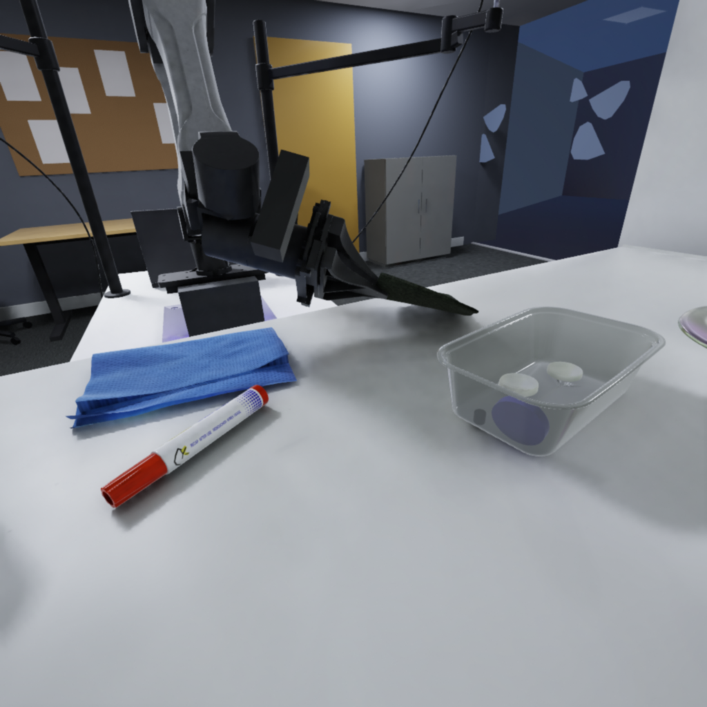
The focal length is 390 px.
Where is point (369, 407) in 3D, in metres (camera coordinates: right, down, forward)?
(0.014, 0.046, 0.335)

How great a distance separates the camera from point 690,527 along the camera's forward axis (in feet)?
0.708

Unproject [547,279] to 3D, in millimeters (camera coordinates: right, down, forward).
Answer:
(322, -123, 647)

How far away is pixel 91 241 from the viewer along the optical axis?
44.26 inches

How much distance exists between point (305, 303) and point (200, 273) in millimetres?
370

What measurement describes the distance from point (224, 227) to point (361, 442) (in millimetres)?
257

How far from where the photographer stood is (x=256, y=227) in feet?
1.055

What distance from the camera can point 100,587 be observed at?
7.86 inches

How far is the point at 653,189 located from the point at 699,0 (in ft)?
0.944

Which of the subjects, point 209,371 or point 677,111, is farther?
point 677,111

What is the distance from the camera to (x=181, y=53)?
0.421m

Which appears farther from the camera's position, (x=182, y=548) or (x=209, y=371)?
(x=209, y=371)

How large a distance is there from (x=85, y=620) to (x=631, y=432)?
356mm

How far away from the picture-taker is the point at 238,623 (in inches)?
7.12

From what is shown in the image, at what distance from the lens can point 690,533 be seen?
0.696ft

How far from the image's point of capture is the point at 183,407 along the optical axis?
1.141 ft

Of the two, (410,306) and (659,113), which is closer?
(410,306)
